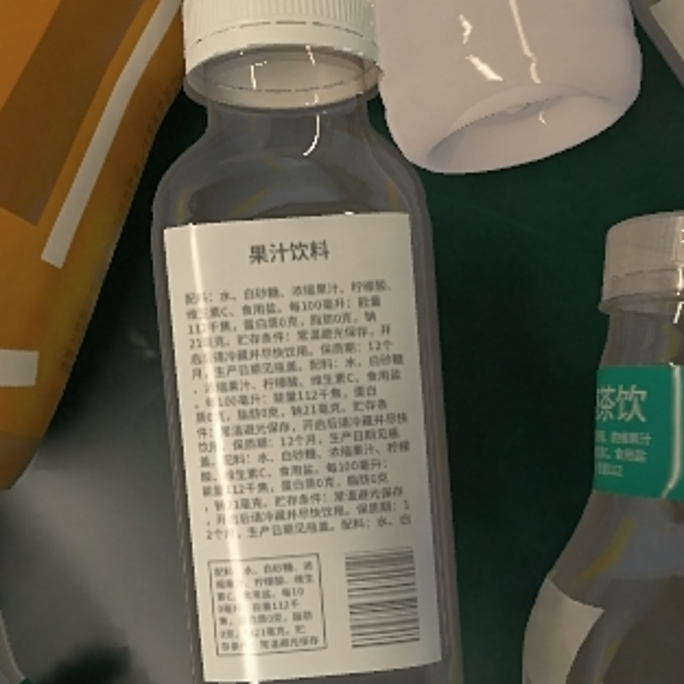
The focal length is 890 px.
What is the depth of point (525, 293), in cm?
22.2
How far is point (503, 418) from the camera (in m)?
0.223
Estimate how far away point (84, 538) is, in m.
0.220
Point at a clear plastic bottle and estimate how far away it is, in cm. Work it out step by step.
Location: (289, 254)
Edges: (168, 417), (443, 392)
Apparent size = √((443 − 168)² + (417 − 392)²) = 276 px
Real size ≈ 5.2 cm
Depth = focal length × real size ÷ apparent size = 890 × 5.2 ÷ 276 = 16.8 cm
